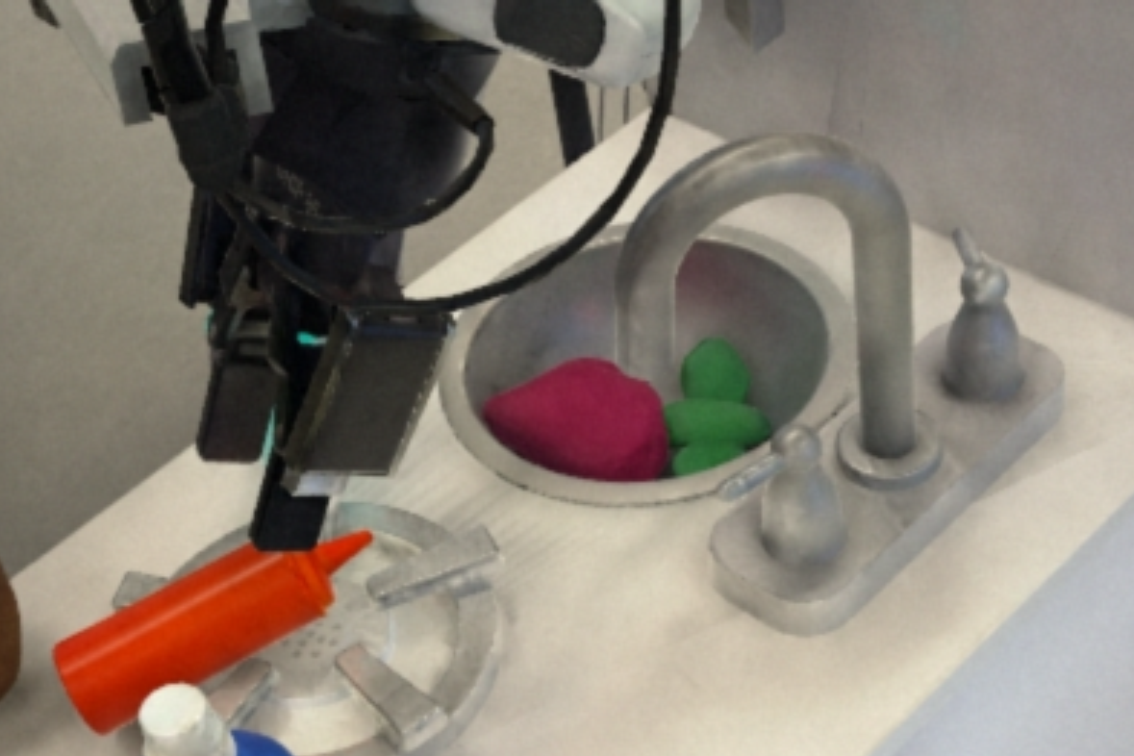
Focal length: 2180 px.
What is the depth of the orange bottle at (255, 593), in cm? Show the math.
Actual span ≈ 11.3 cm
Edge pixels: (69, 696), (369, 532)
Apparent span = √((369 − 69)² + (696 − 532)²) = 342 px
Distance from the camera = focal length × actual span ÷ apparent span = 2180 × 11.3 ÷ 342 = 72.0 cm
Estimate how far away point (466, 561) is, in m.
0.76
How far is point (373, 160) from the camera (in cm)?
62.0
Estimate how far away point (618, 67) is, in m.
0.59
